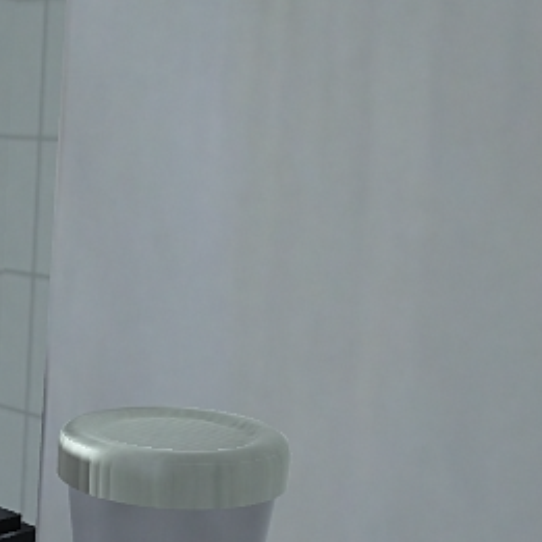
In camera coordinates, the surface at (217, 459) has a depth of 11.1 inches.
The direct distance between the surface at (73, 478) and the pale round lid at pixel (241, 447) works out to 1.8 inches.
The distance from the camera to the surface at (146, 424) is 12.5 inches.
